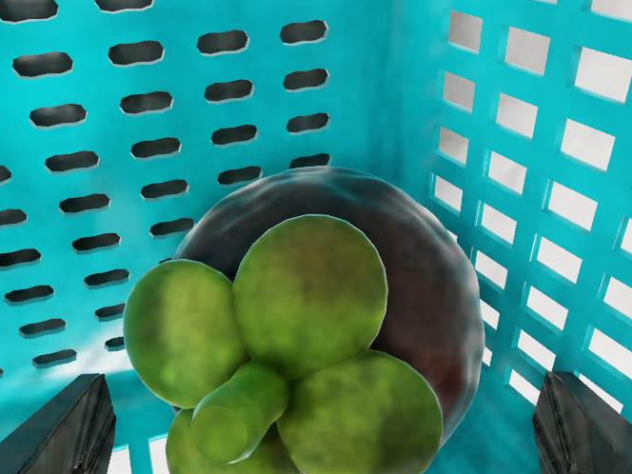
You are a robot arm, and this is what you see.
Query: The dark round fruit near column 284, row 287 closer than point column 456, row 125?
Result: yep
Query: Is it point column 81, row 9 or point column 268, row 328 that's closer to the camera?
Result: point column 268, row 328
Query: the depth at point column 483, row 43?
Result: 0.099 m
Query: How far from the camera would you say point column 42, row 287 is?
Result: 0.127 m
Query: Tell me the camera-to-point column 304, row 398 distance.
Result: 0.078 m
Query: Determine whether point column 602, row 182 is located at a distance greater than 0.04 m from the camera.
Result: yep
